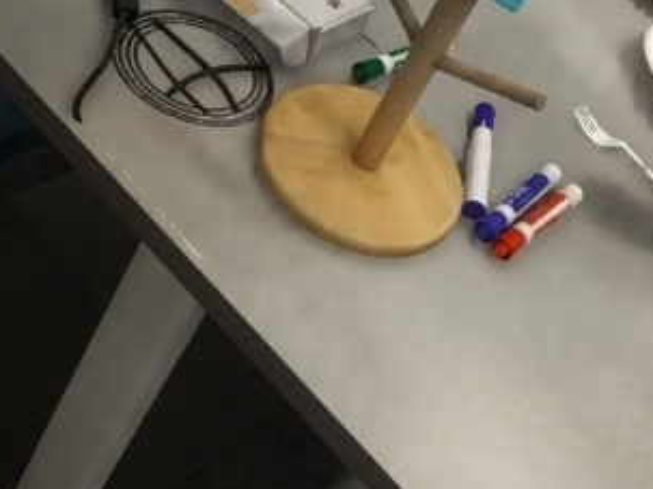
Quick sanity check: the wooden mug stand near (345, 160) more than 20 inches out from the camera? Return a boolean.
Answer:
true
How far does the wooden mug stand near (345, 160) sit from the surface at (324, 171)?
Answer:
approx. 0.9 inches
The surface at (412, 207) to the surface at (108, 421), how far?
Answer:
approx. 13.7 inches
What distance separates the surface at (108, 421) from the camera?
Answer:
approx. 36.6 inches
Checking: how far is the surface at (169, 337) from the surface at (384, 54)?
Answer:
approx. 11.4 inches
